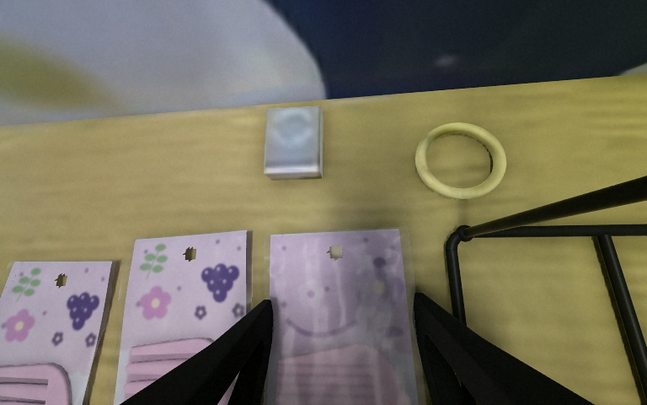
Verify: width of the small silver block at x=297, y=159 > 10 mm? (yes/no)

Yes.

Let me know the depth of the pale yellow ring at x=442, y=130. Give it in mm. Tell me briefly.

123 mm, roughly.

